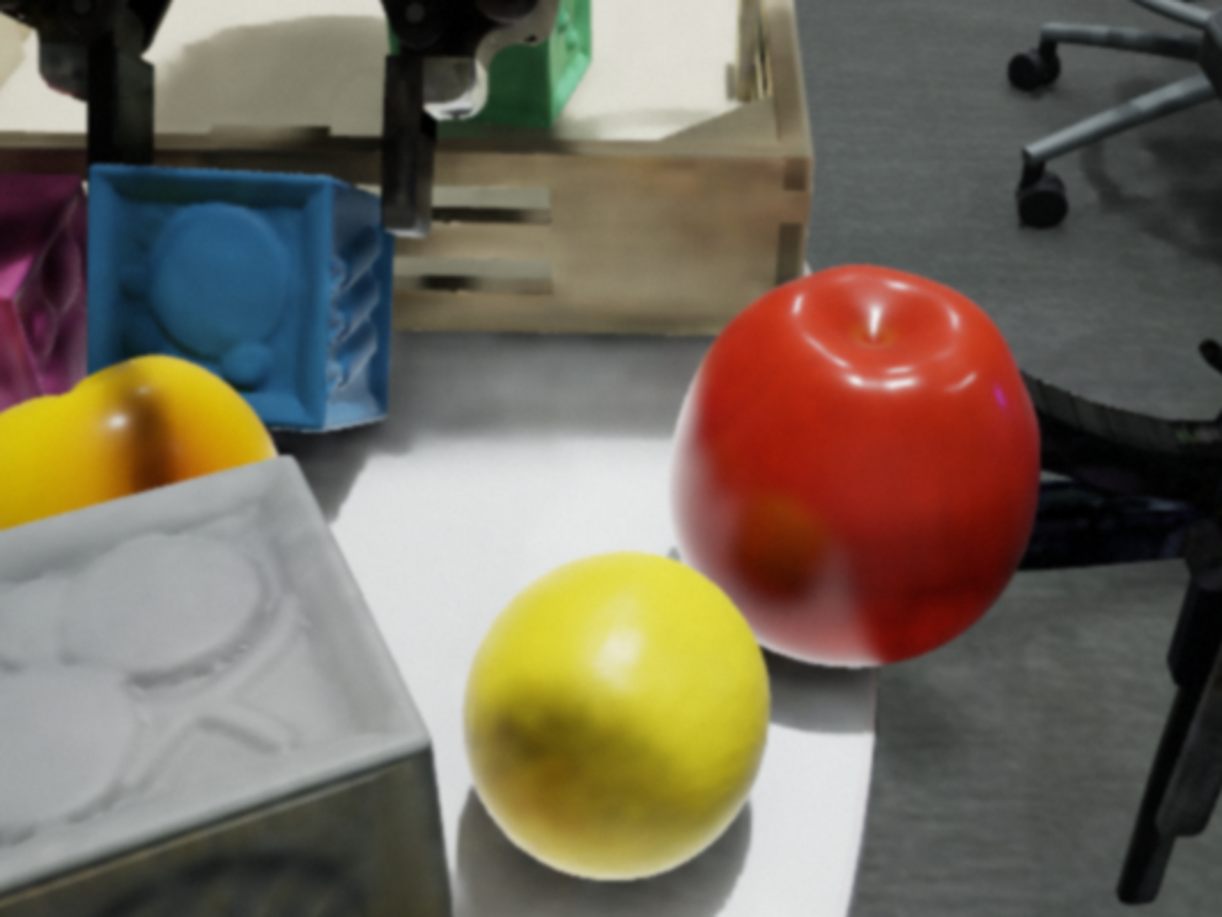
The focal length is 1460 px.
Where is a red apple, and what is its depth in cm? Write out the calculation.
Location: (924, 414)
Edge pixels: (854, 264), (854, 665)
Apparent size = 665 - 264 = 401 px
True size ≈ 7.8 cm
Depth = focal length · true size / apparent size = 1460 · 7.8 / 401 = 28.4 cm
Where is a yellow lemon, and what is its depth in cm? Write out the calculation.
Location: (607, 777)
Edge pixels: (615, 551), (615, 880)
Apparent size = 880 - 551 = 329 px
True size ≈ 5.5 cm
Depth = focal length · true size / apparent size = 1460 · 5.5 / 329 = 24.4 cm
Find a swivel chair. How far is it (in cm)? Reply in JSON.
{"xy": [1034, 194], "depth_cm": 187.2}
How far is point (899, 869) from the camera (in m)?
1.16
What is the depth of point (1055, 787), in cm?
121.6
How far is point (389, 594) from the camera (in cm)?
32.2
